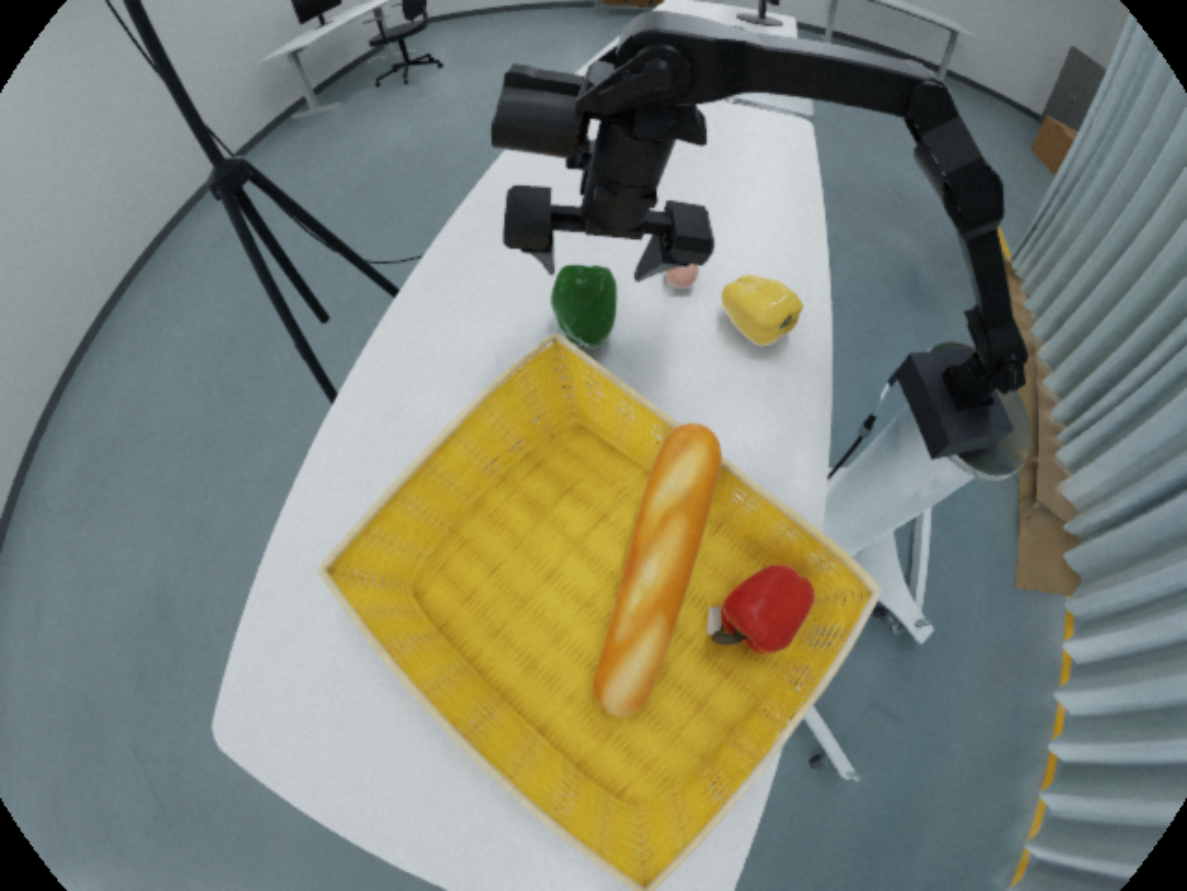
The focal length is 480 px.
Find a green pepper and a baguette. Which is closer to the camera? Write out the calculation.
Green pepper: at (579, 320), depth: about 50.7 cm
Baguette: at (666, 574), depth: about 36.5 cm
Compare the depths: 36.5 < 50.7
Closer: baguette
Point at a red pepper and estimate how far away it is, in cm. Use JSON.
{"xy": [759, 611], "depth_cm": 33.6}
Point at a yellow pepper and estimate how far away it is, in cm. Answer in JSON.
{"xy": [778, 314], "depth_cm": 48.5}
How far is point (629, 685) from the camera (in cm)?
35.1
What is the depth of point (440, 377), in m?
0.56
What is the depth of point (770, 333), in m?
0.50
